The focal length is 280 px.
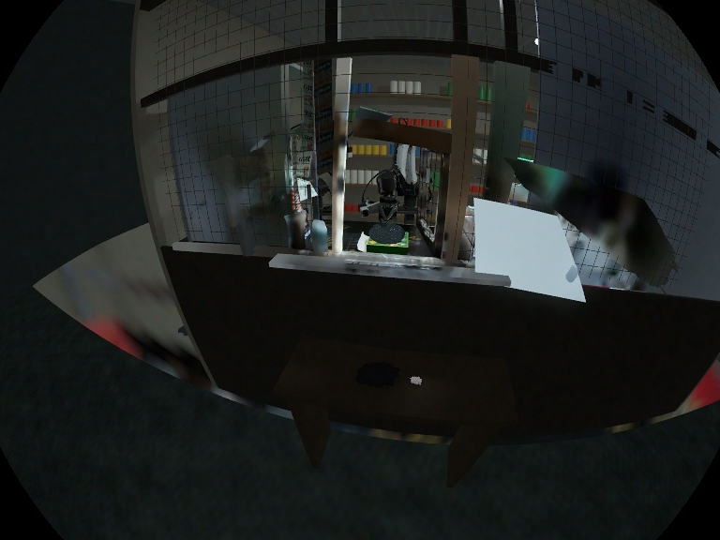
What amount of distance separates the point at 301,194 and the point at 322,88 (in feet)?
1.132

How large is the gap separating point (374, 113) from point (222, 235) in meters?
0.719

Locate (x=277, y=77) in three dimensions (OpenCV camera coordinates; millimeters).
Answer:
(-253, -588, 675)

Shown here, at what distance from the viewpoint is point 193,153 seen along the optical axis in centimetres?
83.9

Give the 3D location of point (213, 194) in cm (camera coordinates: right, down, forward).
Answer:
(-54.8, -28.2, 90.7)

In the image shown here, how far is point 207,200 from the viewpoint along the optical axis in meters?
0.923

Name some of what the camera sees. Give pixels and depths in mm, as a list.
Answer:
- dark irregular blob [376,374]: 849 mm
- black mosquito coil [380,234]: 930 mm

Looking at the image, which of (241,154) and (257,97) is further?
(241,154)

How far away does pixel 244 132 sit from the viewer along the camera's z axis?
0.777m

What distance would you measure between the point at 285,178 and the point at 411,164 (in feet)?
1.997

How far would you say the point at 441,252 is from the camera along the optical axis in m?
0.857

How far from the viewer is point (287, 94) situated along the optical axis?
0.697 meters

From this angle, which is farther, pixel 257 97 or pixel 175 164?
pixel 175 164

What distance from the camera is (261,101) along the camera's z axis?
2.360 feet

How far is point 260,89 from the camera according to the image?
700 millimetres

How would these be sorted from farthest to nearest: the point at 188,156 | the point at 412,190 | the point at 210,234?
the point at 412,190 > the point at 210,234 > the point at 188,156

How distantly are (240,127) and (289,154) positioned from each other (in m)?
0.208

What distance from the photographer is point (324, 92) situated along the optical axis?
0.685m
